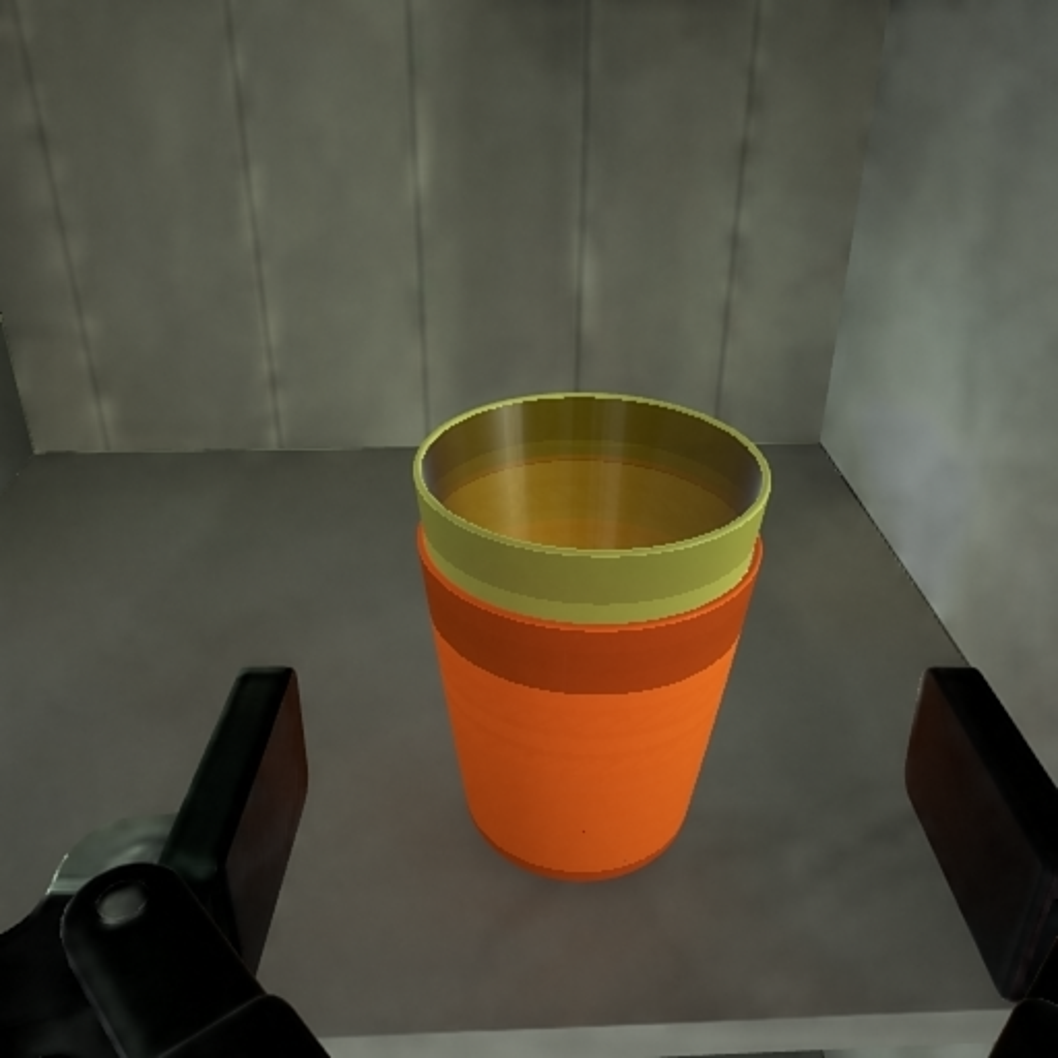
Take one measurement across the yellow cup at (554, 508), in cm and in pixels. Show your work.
Real size ≈ 6.9 cm
Endpoints: (419, 508), (764, 508)
Size in pixels = 764 − 419 = 345 px
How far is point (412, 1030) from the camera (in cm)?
22.3
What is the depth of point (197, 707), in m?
0.31
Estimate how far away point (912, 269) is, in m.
0.37
